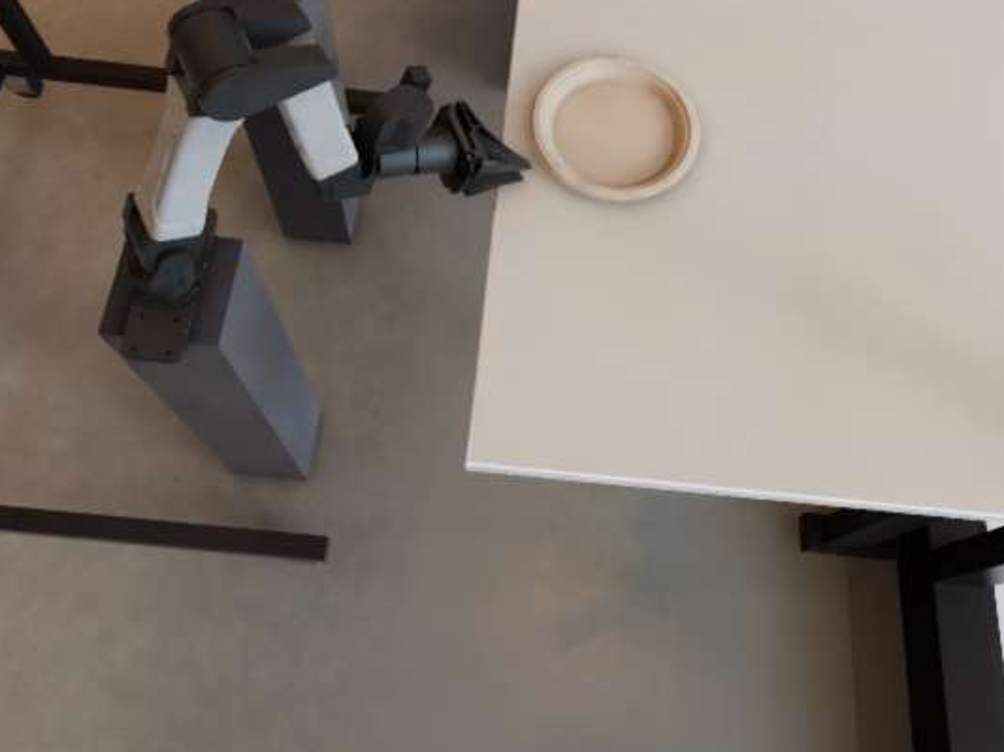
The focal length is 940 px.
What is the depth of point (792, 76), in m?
1.33
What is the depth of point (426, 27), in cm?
224.9
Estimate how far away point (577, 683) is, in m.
1.66
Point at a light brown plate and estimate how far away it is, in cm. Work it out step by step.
Position in the image: (643, 127)
Edges: (538, 90), (689, 165)
Size in pixels = sqrt((689 - 538)^2 + (165 - 90)^2) = 169 px
Actual size: about 22.5 cm
Depth = focal length * actual size / size in pixels = 940 * 22.5 / 169 = 125.1 cm
